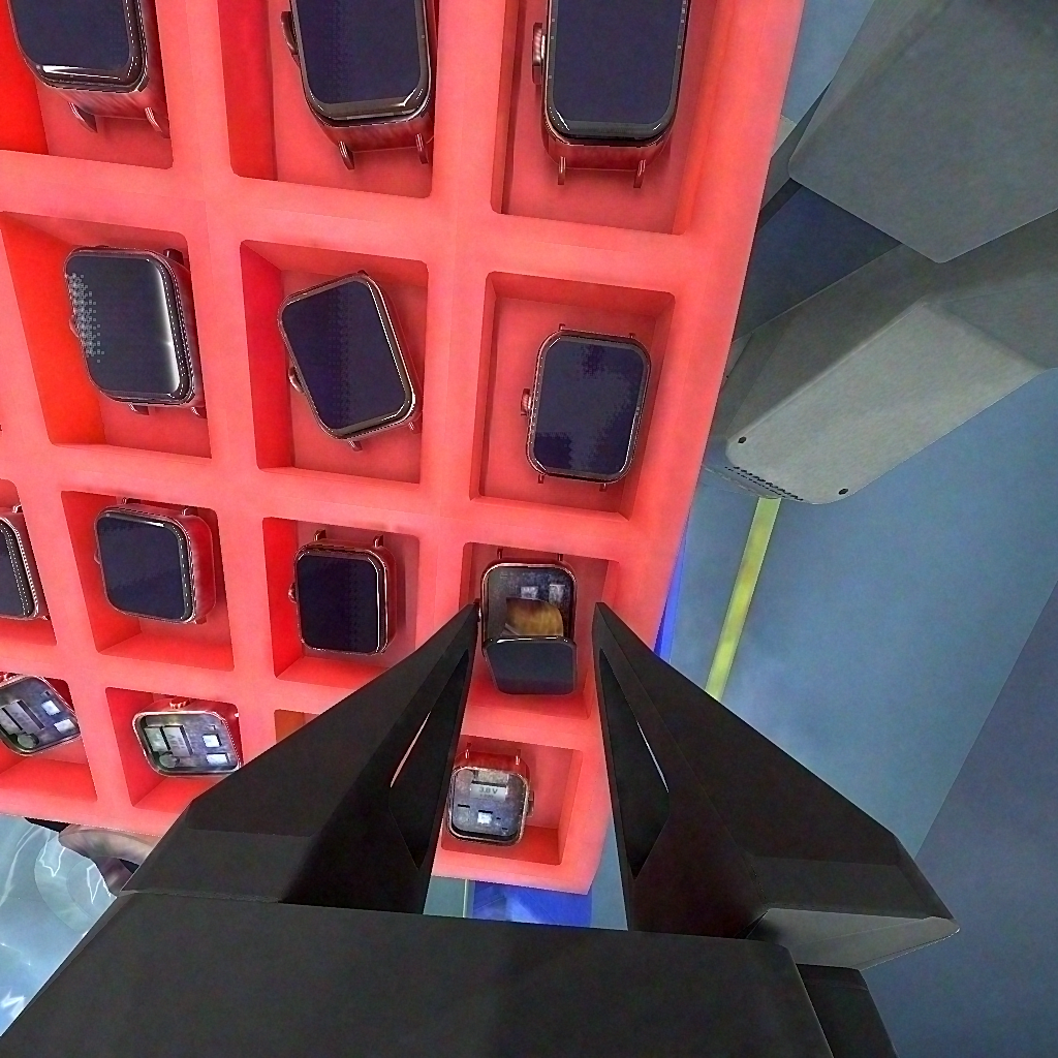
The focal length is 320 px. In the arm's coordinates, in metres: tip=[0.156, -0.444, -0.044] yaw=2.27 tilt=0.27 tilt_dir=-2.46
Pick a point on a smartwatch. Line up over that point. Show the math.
Smartwatch: at (596, 74)
Going straight down, the gripper lands at: (535, 608)
Offset right in the image ≈ 0.012 m
Offset up in the image ≈ 0.148 m
Image right, in the arm's axes = (cos(yaw), sin(yaw)) = (cos(2.27), sin(2.27)) = (-0.644, 0.765)
Image up, in the arm's axes = (-sin(yaw), cos(yaw)) = (-0.765, -0.644)
Move = offset right × image right + offset up × image up = 0.012 × (-0.644, 0.765) + 0.148 × (-0.765, -0.644) = (-0.121, -0.086) m
New position = tip + move = (0.156, -0.444) + (-0.121, -0.086) = (0.035, -0.530) m
Length of the move = √((-0.121)² + (-0.086)²) = 0.148 m
Lined up before moving (within 0.02 m)? 0.148 ≥ 0.02, so no
